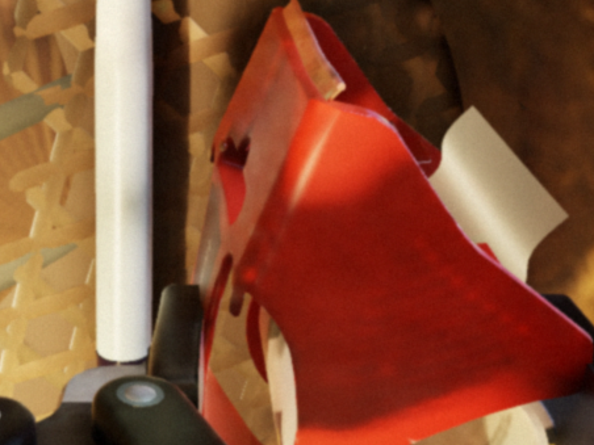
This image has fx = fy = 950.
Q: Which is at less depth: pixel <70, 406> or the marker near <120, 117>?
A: Pixel <70, 406>.
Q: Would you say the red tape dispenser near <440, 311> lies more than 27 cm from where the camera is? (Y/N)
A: N.
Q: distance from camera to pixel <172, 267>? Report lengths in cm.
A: 20.1 cm.
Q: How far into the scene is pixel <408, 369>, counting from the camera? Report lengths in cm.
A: 13.9 cm.
